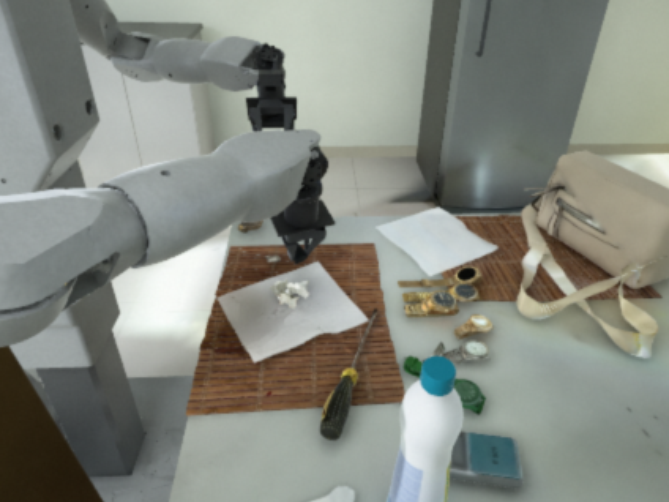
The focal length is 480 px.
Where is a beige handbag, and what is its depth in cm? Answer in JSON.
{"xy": [606, 212], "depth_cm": 94.4}
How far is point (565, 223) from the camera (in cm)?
103.4
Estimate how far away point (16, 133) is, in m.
0.702
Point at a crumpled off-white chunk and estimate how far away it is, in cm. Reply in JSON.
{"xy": [300, 289], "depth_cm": 86.6}
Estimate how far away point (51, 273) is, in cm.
38.7
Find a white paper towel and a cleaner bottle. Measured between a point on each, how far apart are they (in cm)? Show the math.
White paper towel: at (278, 325), depth ≈ 81.1 cm
Cleaner bottle: at (428, 463), depth ≈ 44.8 cm
Offset across the image ≈ 20.5 cm
Depth offset = 81.1 - 44.8 = 36.3 cm
Total distance = sqrt(offset across the image^2 + depth offset^2) = sqrt(20.5^2 + 36.3^2) = 41.7 cm
